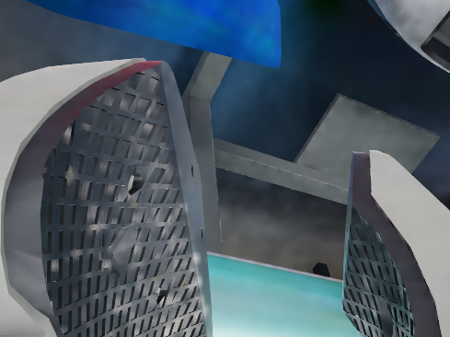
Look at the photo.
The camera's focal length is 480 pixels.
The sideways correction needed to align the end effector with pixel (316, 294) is 1.3 centimeters right.
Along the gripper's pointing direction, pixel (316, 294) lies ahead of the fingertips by 8.5 centimeters.
